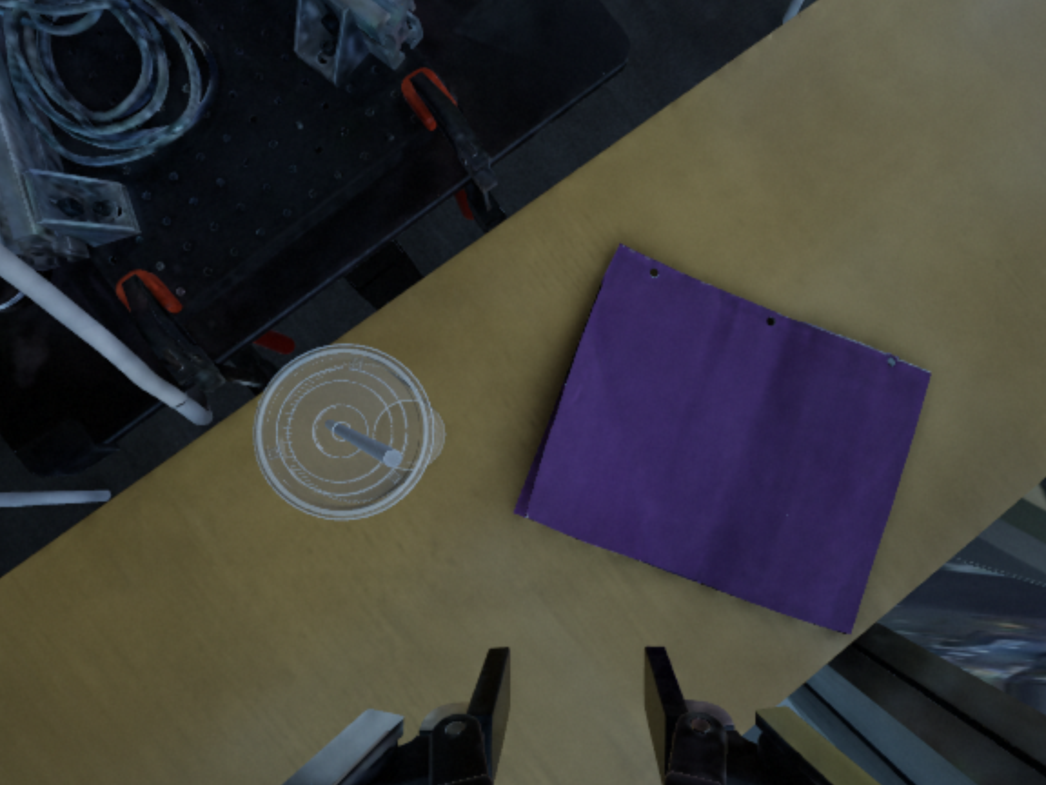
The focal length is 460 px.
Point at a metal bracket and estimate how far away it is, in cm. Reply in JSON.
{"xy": [84, 200], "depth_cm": 34.8}
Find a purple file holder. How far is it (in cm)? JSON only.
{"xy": [701, 424], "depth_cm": 37.9}
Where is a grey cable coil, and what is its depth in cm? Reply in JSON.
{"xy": [28, 8], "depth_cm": 32.6}
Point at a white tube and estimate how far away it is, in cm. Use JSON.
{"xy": [77, 322], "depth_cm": 31.9}
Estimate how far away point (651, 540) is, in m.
0.374
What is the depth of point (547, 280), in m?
0.386
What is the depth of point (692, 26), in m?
1.175
